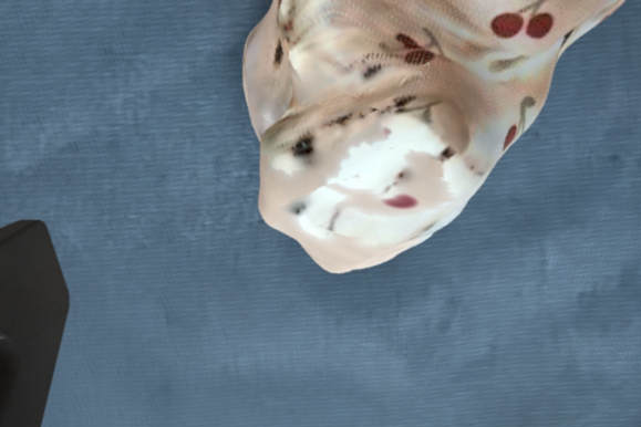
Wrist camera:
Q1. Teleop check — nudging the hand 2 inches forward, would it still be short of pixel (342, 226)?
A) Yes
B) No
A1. B)

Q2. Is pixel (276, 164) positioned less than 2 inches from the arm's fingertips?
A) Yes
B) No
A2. A)

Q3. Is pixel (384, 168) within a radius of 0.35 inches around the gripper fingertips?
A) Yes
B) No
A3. B)

